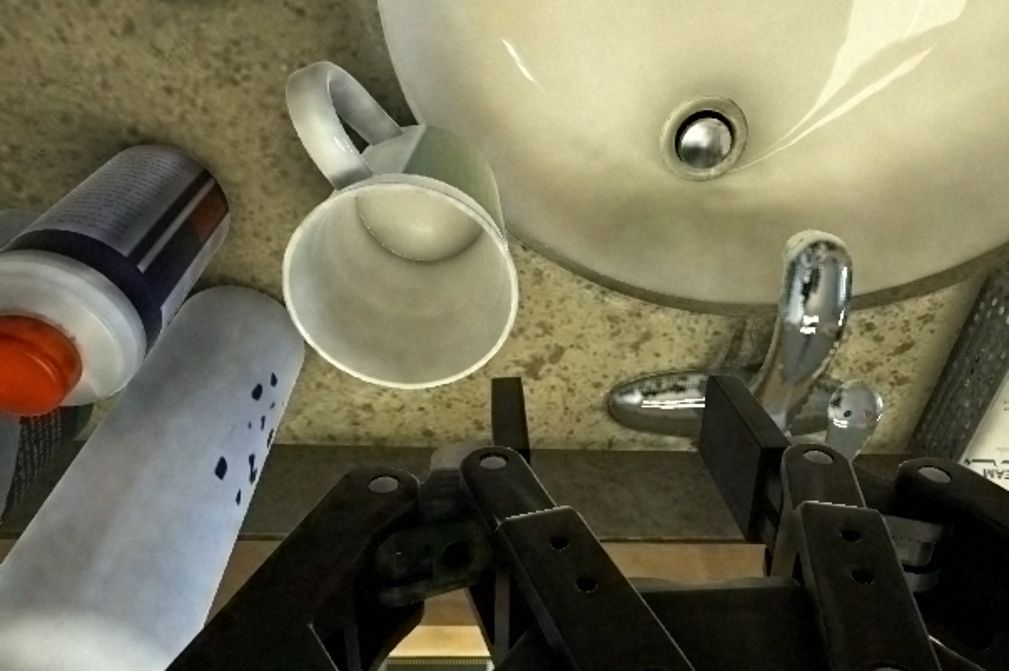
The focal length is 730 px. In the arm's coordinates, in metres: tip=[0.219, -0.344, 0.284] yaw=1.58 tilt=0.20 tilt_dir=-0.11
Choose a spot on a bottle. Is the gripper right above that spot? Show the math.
Bottle: pixel (142, 232)
Spot straight below the gripper: (538, 65)
Error right in the picture: about -0.171 m
Error up in the picture: about -0.023 m
Picture right, in the arm's axes = (cos(yaw), sin(yaw)) = (cos(1.58), sin(1.58)) = (-0.009, 1.000)
Picture up, in the arm's axes = (-sin(yaw), cos(yaw)) = (-1.000, -0.009)
Move = error right * picture right + error up * picture up = -0.171 * (-0.009, 1.000) + (-0.023) * (-1.000, -0.009) = (0.025, -0.171) m
Target = tip + move = (0.219, -0.344) + (0.025, -0.171) = (0.244, -0.515) m
Length of the move = sqrt(0.025^2 + (-0.171)^2) = 0.173 m
Lined up (within 0.02 m)? 0.173 >= 0.02, so no
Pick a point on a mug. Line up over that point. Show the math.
Mug: pixel (401, 304)
Spot straight below the gripper: (538, 65)
Error right in the picture: about -0.073 m
Error up in the picture: about -0.072 m
Picture right, in the arm's axes = (cos(yaw), sin(yaw)) = (cos(1.58), sin(1.58)) = (-0.009, 1.000)
Picture up, in the arm's axes = (-sin(yaw), cos(yaw)) = (-1.000, -0.009)
Move = error right * picture right + error up * picture up = -0.073 * (-0.009, 1.000) + (-0.072) * (-1.000, -0.009) = (0.073, -0.072) m
Target = tip + move = (0.219, -0.344) + (0.073, -0.072) = (0.292, -0.416) m
Length of the move = sqrt(0.073^2 + (-0.072)^2) = 0.103 m
Lined up to begin with (within 0.02 m)? 0.103 >= 0.02, so no
